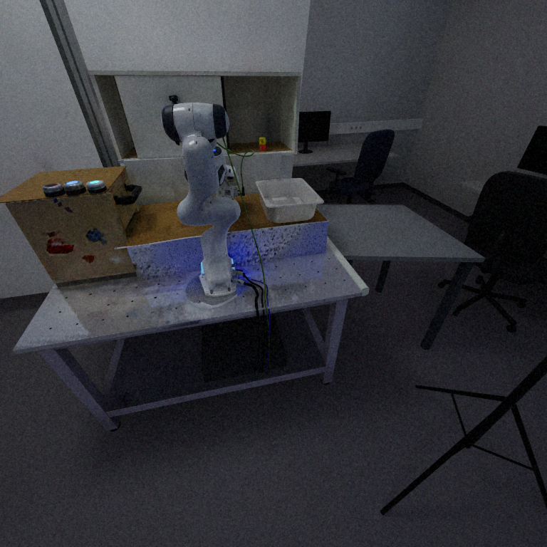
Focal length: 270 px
Estimate how far from the lens the white plastic bin at (281, 193) is. Measure in metres. roughly 1.66 m
For point (421, 311) and point (82, 491), which is farther from the camera? point (421, 311)
Would you say point (282, 454) or point (382, 531) is farther from the camera? point (282, 454)
Please compute the straight-line distance between the white plastic bin at (281, 193) and point (204, 170). Measure in metres. roughly 0.82 m
In terms of distance to the camera, which is greater: point (501, 252) or point (239, 270)? point (501, 252)
So how far away from us is point (204, 170) in this picture (metres)? roughly 0.91 m
